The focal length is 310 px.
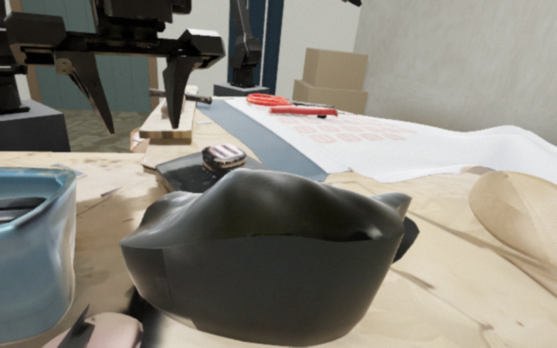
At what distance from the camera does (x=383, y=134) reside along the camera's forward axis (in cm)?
58.7

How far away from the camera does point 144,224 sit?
216mm

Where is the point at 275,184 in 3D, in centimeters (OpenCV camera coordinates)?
(-0.2, 0.6, 16.2)

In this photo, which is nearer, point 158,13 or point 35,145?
point 158,13

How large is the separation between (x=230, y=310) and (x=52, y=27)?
10.35 inches

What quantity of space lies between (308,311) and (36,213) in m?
0.152

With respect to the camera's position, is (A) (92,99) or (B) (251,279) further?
(A) (92,99)

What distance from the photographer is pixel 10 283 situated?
0.500 ft

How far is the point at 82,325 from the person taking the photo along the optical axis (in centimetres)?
18.2

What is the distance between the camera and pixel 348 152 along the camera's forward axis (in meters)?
0.474

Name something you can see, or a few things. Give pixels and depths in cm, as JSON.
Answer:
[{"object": "white sheet", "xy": [332, 165], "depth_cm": 43.1}, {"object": "black plastic bag", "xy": [296, 236], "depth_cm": 13.9}, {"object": "hammer", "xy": [209, 100], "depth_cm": 67.8}]

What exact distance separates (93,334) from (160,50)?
0.877ft

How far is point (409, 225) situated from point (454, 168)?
11.7 centimetres

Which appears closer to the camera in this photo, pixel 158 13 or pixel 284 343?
pixel 284 343

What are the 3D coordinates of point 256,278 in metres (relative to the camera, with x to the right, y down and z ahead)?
(-0.011, 0.052, 0.152)

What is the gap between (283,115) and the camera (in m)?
0.637

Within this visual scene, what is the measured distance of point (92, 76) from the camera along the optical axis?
0.919 ft

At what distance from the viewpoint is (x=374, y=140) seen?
542mm
